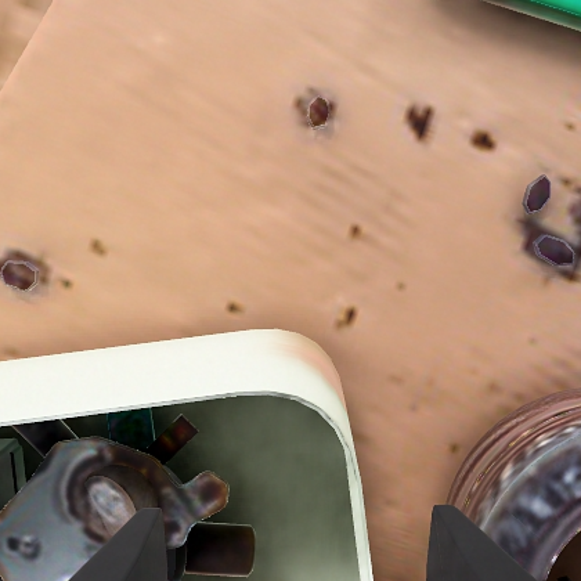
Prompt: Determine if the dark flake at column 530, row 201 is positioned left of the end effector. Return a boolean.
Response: false

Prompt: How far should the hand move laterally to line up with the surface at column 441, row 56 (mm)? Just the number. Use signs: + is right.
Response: 41

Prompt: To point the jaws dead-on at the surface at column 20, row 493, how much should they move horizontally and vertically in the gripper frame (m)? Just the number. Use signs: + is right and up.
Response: -0.066, -0.043

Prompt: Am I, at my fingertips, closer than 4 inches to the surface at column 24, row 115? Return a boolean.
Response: false

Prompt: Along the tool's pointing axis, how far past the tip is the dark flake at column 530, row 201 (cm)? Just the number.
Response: 11.2

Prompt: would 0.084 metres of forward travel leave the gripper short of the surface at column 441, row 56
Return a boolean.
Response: true

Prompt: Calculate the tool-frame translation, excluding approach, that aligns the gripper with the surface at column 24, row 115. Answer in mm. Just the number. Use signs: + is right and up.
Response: -70, 33

